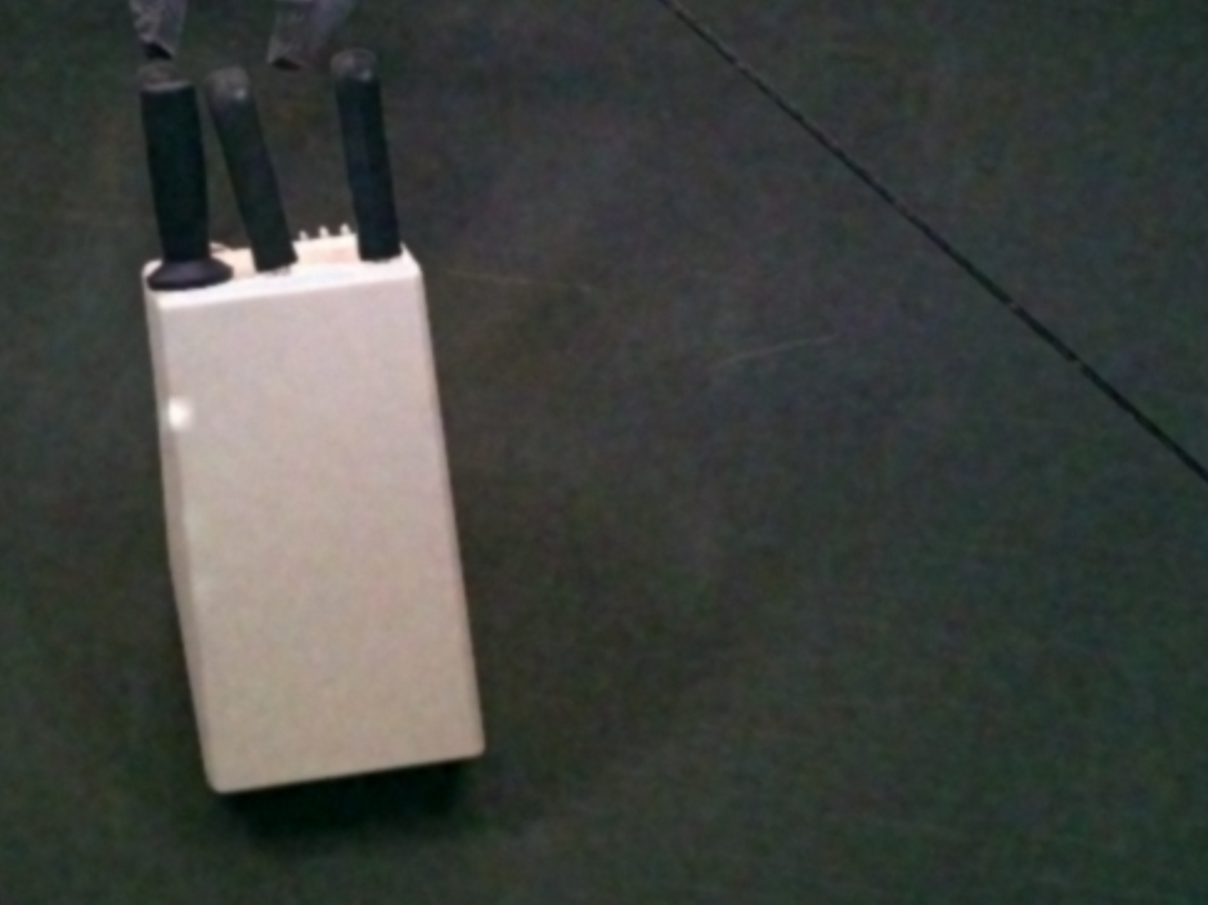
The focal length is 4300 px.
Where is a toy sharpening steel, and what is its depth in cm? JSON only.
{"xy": [172, 135], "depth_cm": 112.6}
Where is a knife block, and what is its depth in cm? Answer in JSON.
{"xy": [311, 545], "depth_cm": 113.9}
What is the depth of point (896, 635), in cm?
121.5
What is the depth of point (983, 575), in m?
1.23
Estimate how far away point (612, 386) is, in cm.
129.5
